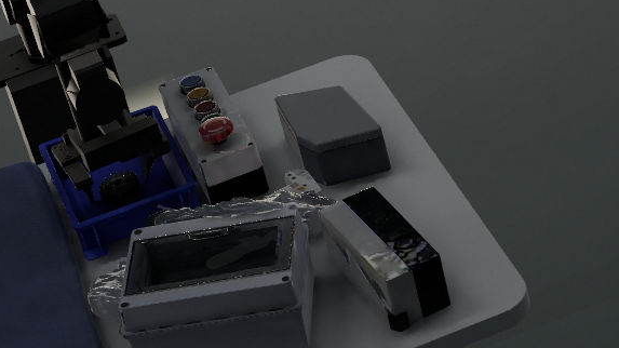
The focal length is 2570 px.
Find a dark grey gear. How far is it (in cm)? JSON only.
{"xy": [130, 186], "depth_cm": 305.1}
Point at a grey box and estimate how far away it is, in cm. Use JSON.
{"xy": [328, 133], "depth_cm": 296.4}
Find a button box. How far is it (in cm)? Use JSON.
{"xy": [223, 146], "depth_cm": 297.9}
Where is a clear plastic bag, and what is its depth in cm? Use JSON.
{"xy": [240, 203], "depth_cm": 280.7}
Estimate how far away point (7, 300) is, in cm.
287.3
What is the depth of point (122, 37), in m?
3.379
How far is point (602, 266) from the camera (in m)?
3.920
